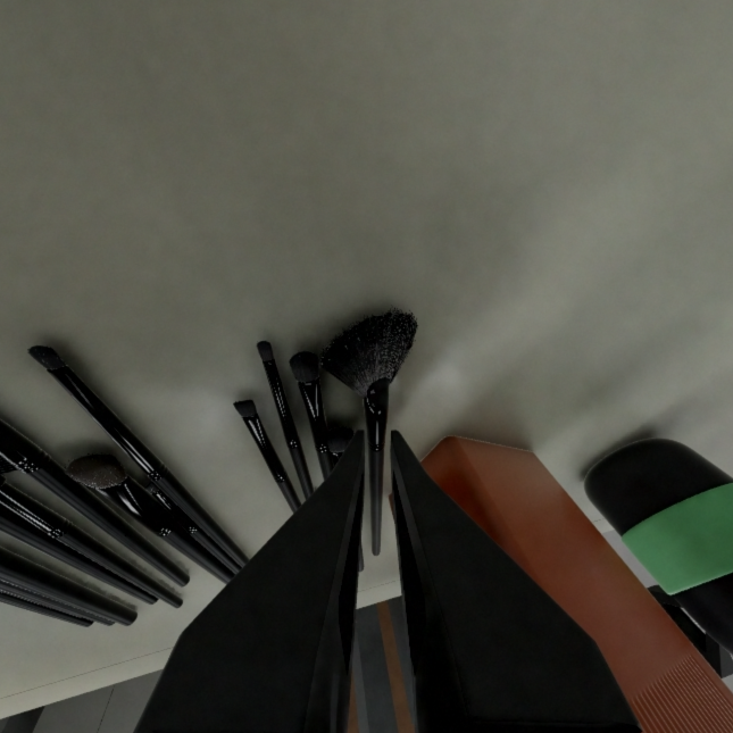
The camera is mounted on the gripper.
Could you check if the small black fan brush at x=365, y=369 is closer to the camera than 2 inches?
No
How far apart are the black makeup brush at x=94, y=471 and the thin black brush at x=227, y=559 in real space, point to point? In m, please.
Roughly 0.106 metres in a straight line.
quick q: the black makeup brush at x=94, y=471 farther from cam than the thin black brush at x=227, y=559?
No
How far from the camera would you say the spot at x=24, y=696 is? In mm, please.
Around 262 millimetres.
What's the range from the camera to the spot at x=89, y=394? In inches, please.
It's roughly 3.0 inches from the lens.
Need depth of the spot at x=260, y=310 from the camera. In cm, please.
Around 7.4 centimetres.
